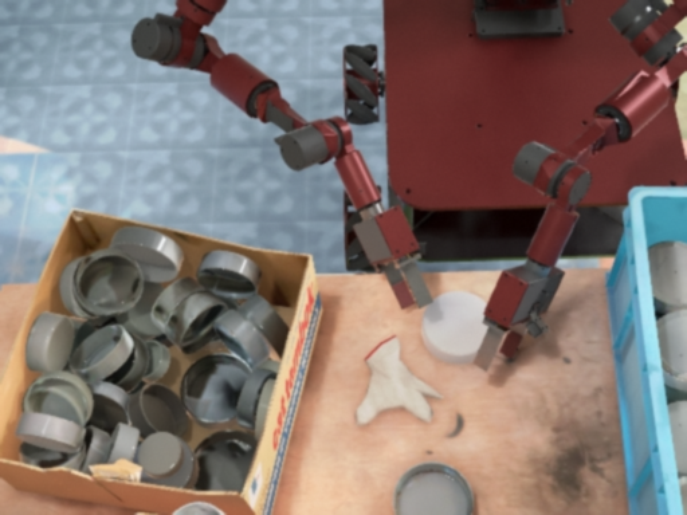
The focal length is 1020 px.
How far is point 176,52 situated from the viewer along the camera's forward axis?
1.66m

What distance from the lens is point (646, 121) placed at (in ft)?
5.06

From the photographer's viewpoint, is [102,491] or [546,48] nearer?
[102,491]

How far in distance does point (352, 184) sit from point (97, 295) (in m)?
0.43

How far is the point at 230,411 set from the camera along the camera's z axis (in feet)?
5.23

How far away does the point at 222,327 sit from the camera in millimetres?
1615

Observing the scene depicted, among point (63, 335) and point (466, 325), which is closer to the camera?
point (63, 335)

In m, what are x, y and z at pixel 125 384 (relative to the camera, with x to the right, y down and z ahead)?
(-0.332, 0.193, 1.549)

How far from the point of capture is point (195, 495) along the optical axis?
1361 mm

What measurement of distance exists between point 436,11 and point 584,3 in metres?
0.30

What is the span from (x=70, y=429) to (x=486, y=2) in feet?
3.71

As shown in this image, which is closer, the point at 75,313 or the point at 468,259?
the point at 75,313

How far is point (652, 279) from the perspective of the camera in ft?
5.01

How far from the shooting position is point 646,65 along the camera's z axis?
1.95m

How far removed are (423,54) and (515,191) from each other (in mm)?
363

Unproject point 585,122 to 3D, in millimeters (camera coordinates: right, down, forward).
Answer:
(451, -251, 1895)

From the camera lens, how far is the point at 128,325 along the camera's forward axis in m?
1.59
